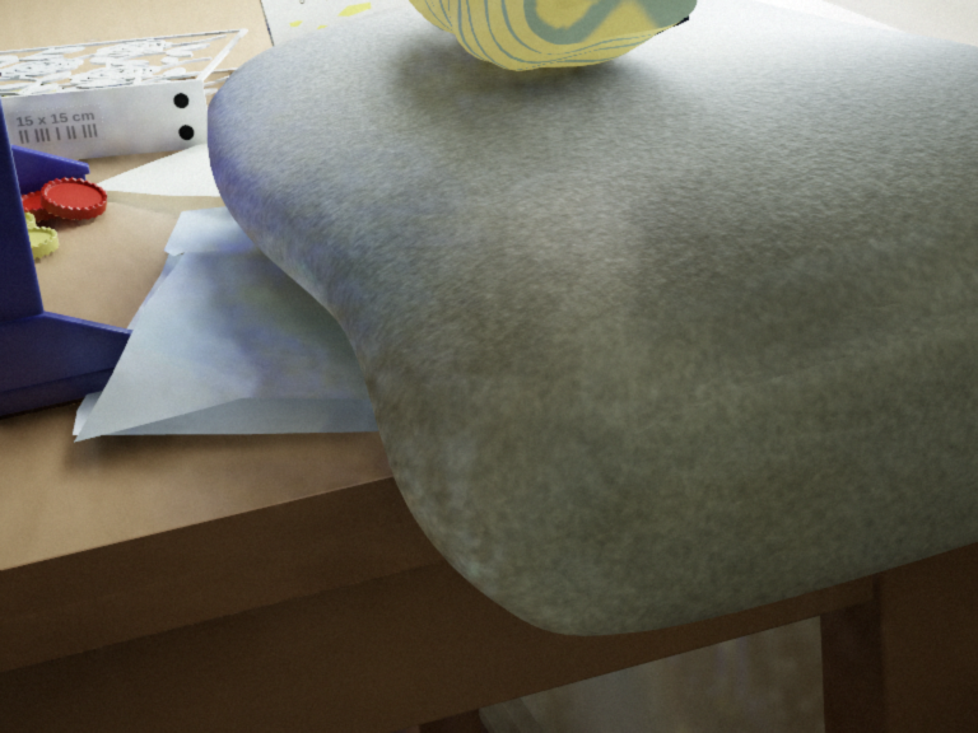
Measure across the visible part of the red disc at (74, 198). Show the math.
Physical size ≈ 3.0 cm
Endpoints: (40, 198), (106, 198)
Size in pixels = 106 − 40 = 66 px
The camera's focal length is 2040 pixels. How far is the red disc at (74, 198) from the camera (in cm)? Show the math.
Depth = focal length × physical size ÷ size in pixels = 2040 × 3.0 ÷ 66 = 92.7 cm
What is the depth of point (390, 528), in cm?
67.7
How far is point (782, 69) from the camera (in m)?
0.72
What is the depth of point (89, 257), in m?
0.91
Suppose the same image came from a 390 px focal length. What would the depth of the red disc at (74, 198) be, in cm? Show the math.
Depth = focal length × physical size ÷ size in pixels = 390 × 3.0 ÷ 66 = 17.7 cm
